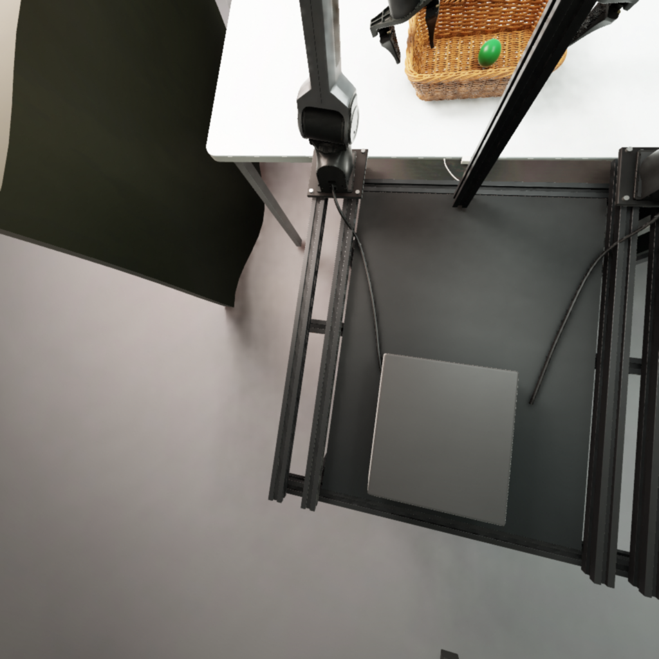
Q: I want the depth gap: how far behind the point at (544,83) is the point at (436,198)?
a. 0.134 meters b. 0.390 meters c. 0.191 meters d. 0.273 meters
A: d
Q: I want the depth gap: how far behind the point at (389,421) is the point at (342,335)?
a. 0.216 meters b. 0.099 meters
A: b
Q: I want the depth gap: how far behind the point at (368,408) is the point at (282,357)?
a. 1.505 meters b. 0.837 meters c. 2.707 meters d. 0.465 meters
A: b
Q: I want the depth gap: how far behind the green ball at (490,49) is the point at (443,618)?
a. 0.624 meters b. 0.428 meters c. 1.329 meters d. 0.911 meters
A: a
